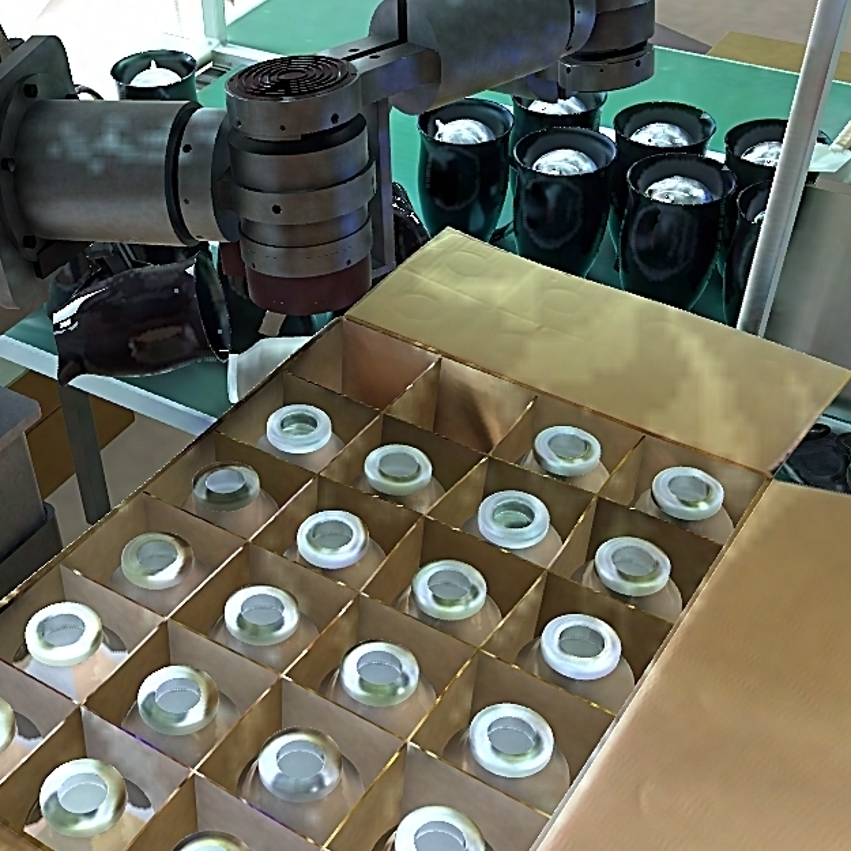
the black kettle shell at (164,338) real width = 0.7 feet.
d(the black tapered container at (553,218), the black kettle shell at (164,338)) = 1.8 feet.
